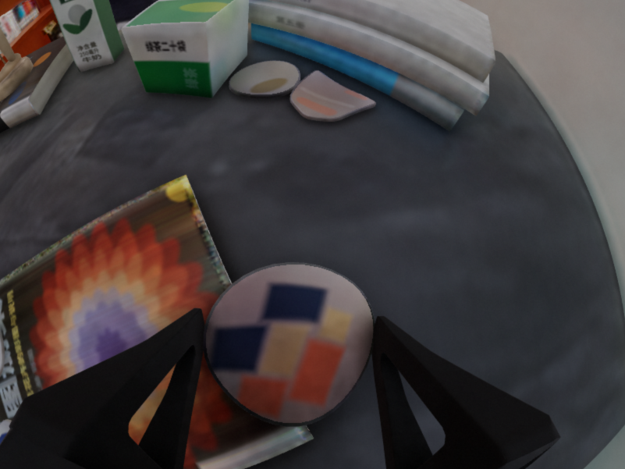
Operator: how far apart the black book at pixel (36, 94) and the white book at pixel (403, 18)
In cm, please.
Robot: 38.2 cm
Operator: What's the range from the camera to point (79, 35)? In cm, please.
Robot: 18.2 cm
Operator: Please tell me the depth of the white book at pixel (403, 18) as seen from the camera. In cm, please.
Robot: 17.7 cm
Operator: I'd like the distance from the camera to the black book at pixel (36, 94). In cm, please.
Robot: 18.2 cm
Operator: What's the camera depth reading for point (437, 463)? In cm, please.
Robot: 4.9 cm
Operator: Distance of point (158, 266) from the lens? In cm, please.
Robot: 13.4 cm
